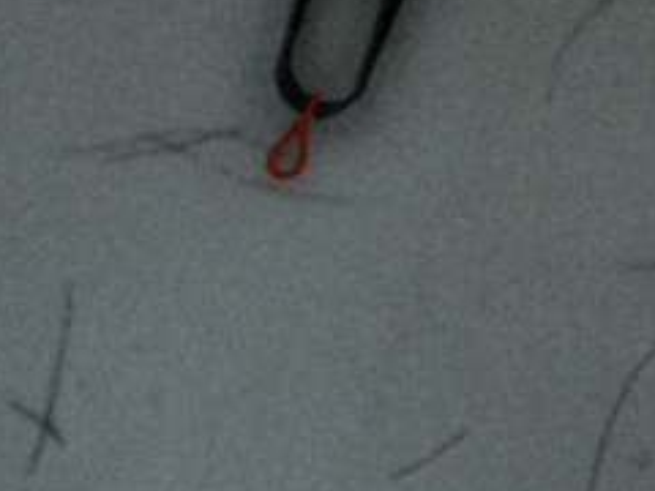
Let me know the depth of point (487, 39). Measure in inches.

14.5in

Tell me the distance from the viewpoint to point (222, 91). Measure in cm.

34.2cm

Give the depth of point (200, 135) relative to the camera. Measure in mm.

338mm

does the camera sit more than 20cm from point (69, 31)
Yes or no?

yes

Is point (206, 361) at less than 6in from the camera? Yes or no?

no

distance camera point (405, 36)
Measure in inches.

14.2in

